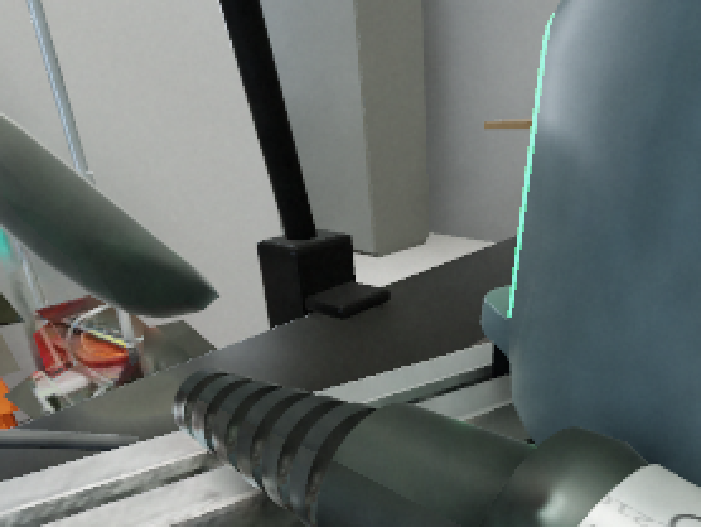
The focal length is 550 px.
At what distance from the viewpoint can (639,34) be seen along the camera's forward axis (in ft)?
0.292

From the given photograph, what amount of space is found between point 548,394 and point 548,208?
0.136ft

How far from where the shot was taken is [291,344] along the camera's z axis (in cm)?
34.1

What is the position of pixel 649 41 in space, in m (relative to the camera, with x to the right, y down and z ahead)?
(0.046, -0.032, 0.086)

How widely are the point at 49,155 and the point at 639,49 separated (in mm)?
221

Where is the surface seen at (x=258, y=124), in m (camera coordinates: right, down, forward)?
(-0.050, -0.076, 0.375)

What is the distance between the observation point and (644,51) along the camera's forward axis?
8.7 centimetres

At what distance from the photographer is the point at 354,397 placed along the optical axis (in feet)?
0.526

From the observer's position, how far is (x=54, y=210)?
0.785ft

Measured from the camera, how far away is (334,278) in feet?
1.353

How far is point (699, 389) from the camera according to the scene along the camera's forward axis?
0.234ft

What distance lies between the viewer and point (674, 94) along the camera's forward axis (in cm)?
8.0

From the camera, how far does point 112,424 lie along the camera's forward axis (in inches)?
10.39

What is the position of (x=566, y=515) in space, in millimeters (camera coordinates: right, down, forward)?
(27, 31, 60)

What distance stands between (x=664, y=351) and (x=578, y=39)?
0.066 metres
